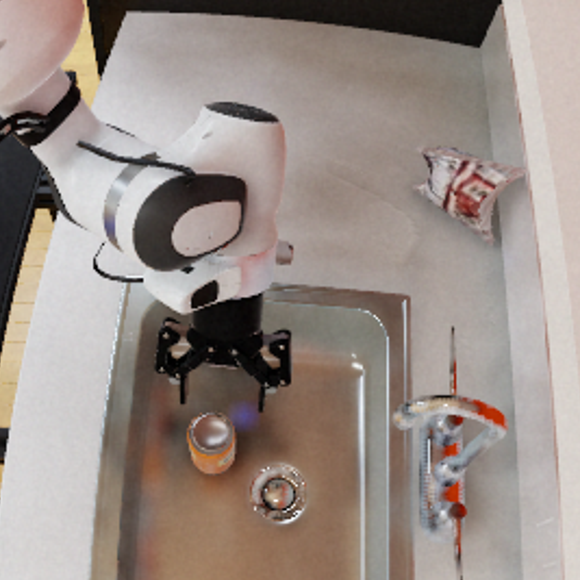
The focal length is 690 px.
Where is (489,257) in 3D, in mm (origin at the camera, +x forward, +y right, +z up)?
(909, 269, 49)

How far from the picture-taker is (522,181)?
86.4 cm

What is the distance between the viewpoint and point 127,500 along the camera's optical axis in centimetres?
74.7

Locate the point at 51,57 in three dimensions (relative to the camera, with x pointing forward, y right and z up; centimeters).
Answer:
(40.9, -15.3, 15.2)

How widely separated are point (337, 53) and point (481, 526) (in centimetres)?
75.9

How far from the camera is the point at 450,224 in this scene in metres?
0.929

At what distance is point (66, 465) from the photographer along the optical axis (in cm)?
73.6

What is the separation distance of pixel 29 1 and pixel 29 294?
1.539m

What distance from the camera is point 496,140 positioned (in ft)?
3.253

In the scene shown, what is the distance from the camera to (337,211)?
92.4cm

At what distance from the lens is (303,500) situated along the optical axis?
0.846 metres

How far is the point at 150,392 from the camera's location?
88.6 cm

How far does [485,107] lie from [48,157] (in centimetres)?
72.1
